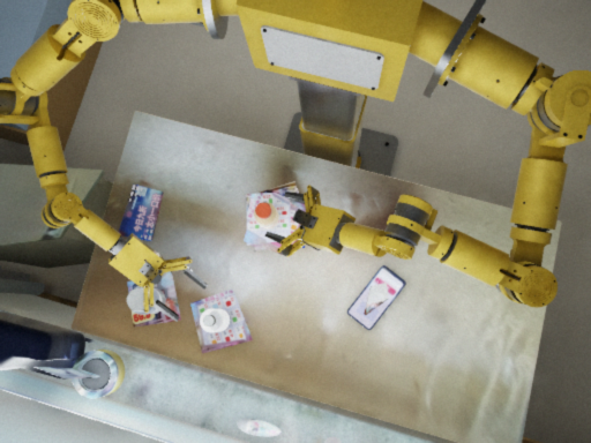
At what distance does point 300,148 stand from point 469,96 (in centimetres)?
72.5

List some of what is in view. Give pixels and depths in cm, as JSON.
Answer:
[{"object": "phone", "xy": [368, 321], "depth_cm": 147.8}, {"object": "square flyer", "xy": [227, 298], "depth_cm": 151.7}]

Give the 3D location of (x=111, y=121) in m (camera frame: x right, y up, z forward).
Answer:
(-0.781, 0.423, 2.412)

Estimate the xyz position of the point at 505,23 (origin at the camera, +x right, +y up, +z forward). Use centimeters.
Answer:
(87.6, 82.8, 237.9)

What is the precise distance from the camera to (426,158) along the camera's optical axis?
7.561ft

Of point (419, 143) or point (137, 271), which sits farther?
point (419, 143)

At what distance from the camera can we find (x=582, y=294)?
2.18m

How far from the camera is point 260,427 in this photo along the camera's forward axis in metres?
1.27

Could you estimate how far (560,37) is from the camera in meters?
2.35

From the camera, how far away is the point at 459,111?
2329 millimetres

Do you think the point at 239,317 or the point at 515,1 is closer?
the point at 239,317

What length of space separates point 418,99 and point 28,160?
1.66m

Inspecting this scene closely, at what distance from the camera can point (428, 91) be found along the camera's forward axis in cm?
107.0

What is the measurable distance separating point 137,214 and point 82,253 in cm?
59.6

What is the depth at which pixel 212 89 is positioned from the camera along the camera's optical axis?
2.41 meters

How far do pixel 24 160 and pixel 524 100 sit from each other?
6.868 ft

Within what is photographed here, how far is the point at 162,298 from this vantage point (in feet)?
4.90

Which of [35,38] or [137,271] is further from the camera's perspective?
[35,38]
